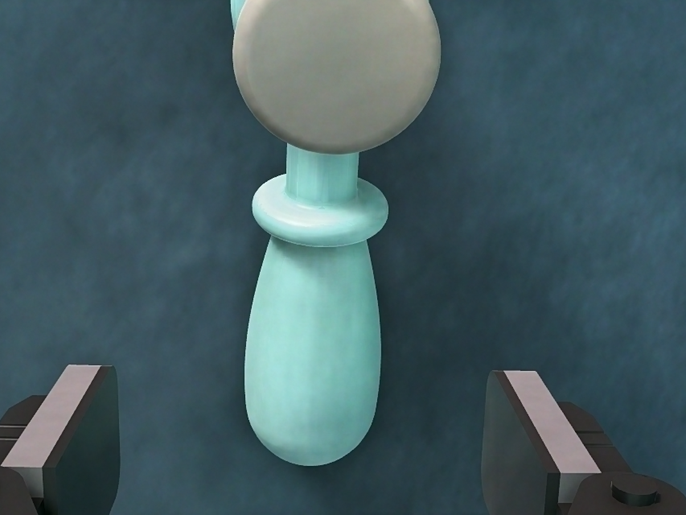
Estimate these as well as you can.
Q1. How much farther away does the teal toy hammer located at <326, 58> sit than pixel <645, 479>, in cm? Digits only.
A1. 4.4

Q2. pixel <352, 317> further from lens than pixel <84, 396>
A2. Yes.

Q3. How much is the distance from pixel <276, 451> to the teal toy hammer located at <326, 58>, in cm? Digits only.
A3. 10.5

Q4. how far away is pixel <422, 47> from the camera in this shot
[cm] Digits only.
A4. 15.7

Q5. How much distance separates the camera from pixel <276, 451>, in cm? Digits only.
A5. 22.8

